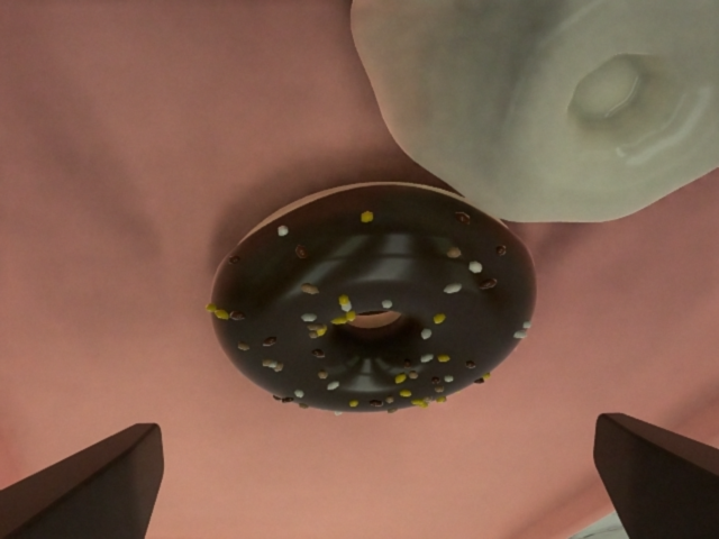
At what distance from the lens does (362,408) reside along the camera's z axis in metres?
0.133

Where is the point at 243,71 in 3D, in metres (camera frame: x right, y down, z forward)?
(-0.019, -0.032, 0.092)

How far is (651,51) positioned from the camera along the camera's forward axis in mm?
62

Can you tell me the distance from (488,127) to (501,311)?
0.049m

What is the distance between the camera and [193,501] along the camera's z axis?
0.743 feet

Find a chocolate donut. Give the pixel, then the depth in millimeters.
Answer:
(296, 321), 107 millimeters

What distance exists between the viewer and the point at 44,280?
5.01 inches

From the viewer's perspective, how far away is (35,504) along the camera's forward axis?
70mm

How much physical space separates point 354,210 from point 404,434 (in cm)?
11.4

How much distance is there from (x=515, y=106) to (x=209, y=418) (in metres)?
0.144

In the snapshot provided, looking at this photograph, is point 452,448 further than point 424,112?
Yes

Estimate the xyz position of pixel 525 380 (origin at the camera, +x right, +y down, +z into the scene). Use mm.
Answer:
(48, 32, 166)

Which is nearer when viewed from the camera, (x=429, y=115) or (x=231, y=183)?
(x=429, y=115)

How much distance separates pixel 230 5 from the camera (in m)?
0.084

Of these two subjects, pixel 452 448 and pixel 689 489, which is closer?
pixel 689 489

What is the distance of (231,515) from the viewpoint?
0.787 feet

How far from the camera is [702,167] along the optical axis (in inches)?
2.89
